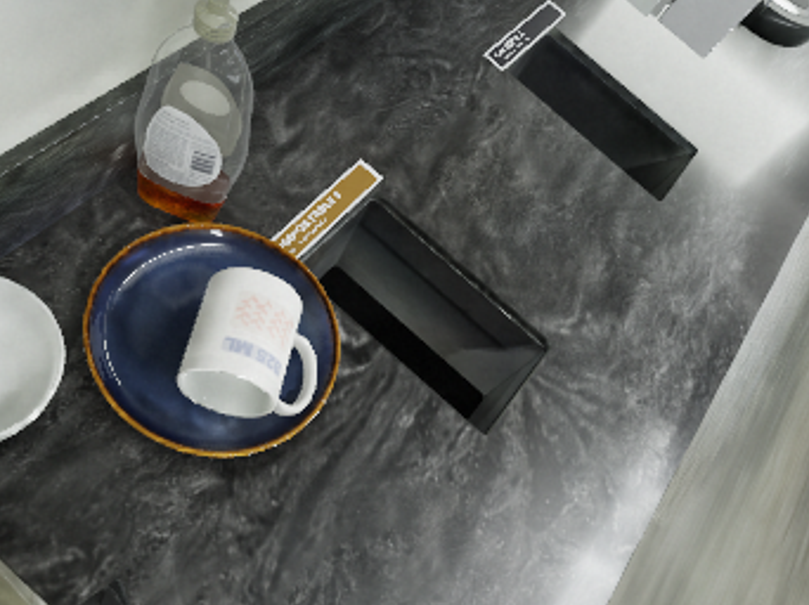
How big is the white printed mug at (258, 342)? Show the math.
Physical span ≈ 12.1 cm
Opposite edges: (234, 415), (280, 279)
Span in pixels = √((280 − 234)² + (415 − 279)²) = 144 px
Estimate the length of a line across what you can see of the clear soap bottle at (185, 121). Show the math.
Physical span ≈ 9.2 cm
Opposite edges: (137, 108), (248, 140)
Span in pixels = √((248 − 137)² + (140 − 108)²) = 116 px
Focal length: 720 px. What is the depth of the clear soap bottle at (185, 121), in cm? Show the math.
Depth = focal length × physical span / span in pixels = 720 × 9.2 / 116 = 57.1 cm
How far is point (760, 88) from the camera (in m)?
1.089
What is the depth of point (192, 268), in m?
0.657
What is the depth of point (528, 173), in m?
0.857
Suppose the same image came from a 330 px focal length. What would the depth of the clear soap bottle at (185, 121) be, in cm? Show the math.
Depth = focal length × physical span / span in pixels = 330 × 9.2 / 116 = 26.2 cm
